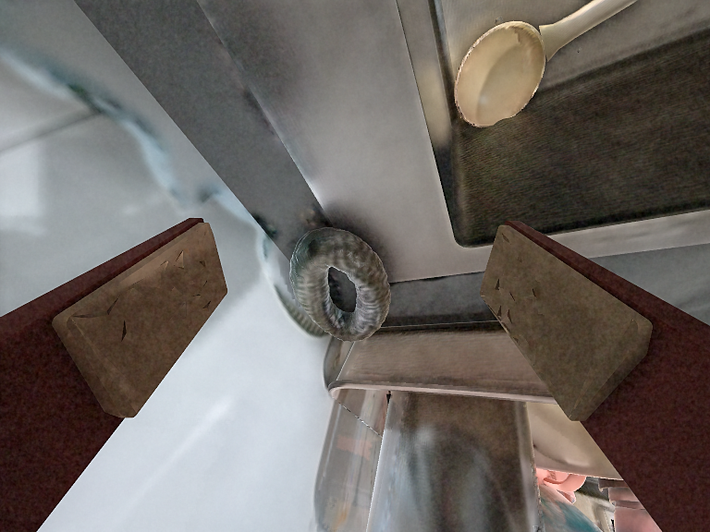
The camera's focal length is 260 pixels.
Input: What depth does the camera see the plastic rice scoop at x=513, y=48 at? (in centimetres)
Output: 22.5 centimetres
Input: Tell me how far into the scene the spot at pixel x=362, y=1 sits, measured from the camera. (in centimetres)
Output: 9.3 centimetres
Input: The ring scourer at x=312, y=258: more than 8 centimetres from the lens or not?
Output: yes
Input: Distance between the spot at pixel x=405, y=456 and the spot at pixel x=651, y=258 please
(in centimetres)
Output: 19.7 centimetres
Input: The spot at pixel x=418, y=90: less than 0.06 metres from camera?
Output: no
